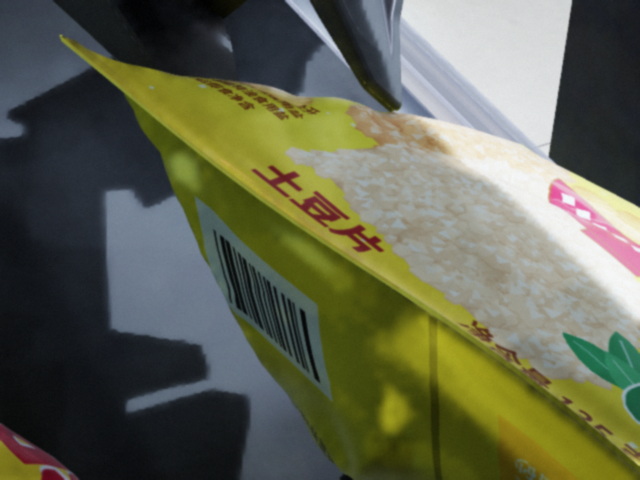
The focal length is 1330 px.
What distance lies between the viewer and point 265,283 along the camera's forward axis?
0.925 feet

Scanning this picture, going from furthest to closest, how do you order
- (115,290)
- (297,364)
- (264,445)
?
(115,290), (264,445), (297,364)

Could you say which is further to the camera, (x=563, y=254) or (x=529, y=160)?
(x=529, y=160)

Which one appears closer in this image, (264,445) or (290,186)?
(290,186)

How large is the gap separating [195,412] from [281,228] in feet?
0.565

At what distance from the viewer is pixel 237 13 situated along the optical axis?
586 mm

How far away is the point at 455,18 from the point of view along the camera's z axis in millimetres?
1711

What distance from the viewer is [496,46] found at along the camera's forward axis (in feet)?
5.465

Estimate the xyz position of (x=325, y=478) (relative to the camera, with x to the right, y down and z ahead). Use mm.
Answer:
(2, 72, 403)

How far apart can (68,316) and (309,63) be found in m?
0.167

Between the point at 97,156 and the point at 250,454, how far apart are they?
0.157 meters

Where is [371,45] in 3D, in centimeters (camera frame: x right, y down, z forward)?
(1.2, -4.5, 30.5)

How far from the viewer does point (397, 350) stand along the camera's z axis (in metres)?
0.250

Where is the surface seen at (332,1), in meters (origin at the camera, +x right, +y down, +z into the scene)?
(0.003, -0.054, 0.300)

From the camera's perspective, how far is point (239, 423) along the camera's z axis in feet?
1.374

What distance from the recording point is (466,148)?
0.291m

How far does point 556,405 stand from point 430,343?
0.127 ft

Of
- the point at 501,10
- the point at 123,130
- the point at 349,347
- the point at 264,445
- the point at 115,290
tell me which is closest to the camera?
the point at 349,347

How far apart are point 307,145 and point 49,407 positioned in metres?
0.187

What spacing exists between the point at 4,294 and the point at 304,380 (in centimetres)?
19.3

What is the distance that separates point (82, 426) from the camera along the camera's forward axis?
1.371 feet

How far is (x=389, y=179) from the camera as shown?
0.268 m
